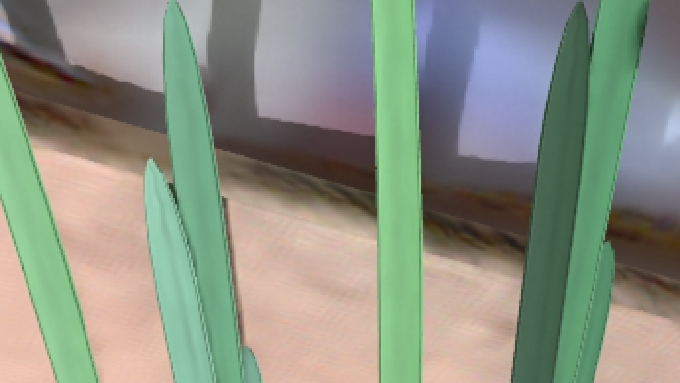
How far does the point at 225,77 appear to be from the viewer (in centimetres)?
18.0

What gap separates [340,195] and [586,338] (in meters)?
0.04

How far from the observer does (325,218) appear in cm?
18.8

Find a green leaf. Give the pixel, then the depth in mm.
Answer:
(401, 372), 213 mm

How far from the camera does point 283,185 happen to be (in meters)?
0.19

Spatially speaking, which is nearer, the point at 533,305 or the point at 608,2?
the point at 608,2

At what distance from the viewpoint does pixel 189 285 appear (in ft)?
0.63

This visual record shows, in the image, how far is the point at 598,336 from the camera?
0.21 m

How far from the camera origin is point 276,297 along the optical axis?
200 mm

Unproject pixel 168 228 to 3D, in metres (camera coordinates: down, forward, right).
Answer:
(0.004, 0.183, -0.019)

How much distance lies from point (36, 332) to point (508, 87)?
67 mm

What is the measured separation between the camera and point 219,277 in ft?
0.63

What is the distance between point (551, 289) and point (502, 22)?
0.107 ft

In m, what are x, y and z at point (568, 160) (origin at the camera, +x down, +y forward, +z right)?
(-0.003, 0.174, 0.025)

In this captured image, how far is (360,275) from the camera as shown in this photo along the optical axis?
7.71 inches

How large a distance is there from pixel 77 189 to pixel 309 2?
0.03 meters
